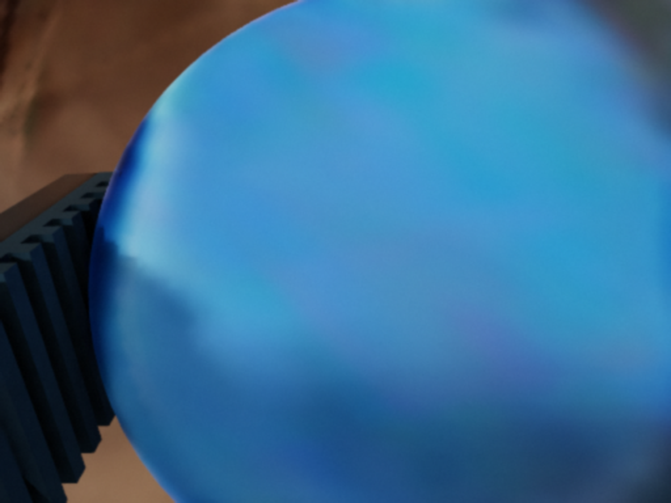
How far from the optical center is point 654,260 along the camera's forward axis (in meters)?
0.053

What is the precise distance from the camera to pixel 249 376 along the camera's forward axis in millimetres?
54

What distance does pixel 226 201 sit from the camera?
55 mm

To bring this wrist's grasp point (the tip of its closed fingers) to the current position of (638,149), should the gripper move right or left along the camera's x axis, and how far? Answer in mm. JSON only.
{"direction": "right", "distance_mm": 23}

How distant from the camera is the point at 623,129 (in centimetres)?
5.3

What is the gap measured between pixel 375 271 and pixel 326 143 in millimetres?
14

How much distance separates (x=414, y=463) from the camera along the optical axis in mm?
53

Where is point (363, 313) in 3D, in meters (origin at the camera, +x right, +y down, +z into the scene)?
(0.003, 0.006, 0.054)

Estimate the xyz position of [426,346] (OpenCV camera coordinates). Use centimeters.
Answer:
(0.9, 0.9, 5.3)

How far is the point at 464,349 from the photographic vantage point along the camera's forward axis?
0.174ft

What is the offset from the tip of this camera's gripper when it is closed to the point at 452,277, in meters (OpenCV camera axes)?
(0.005, 0.003, -0.020)

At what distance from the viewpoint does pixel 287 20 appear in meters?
0.056

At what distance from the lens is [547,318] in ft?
0.173

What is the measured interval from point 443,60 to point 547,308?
2.7cm

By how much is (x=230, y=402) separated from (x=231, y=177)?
23 mm

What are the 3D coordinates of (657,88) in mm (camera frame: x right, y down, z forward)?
(32, -16, 54)

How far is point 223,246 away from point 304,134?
0.046ft

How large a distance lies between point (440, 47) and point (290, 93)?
1.6cm

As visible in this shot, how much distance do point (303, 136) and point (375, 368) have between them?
0.024m

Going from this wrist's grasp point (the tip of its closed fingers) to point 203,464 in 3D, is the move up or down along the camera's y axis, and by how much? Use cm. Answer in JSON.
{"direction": "down", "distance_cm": 2.2}

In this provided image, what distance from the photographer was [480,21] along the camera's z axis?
5.5cm

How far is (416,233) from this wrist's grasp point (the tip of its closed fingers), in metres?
0.019
